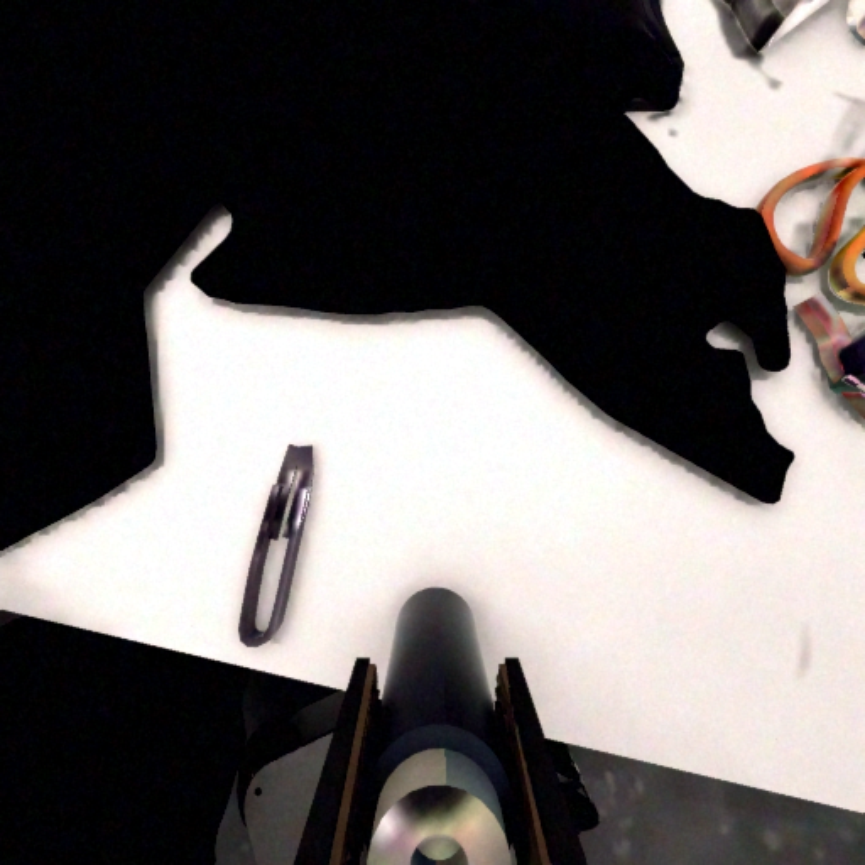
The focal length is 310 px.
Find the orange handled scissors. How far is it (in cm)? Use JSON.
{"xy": [843, 169], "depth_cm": 21.2}
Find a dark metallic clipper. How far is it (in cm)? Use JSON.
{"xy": [296, 514], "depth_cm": 17.6}
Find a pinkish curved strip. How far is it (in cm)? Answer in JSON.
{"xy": [832, 328], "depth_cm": 19.0}
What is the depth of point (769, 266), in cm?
19.5
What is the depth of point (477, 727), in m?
0.074
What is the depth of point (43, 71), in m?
0.218
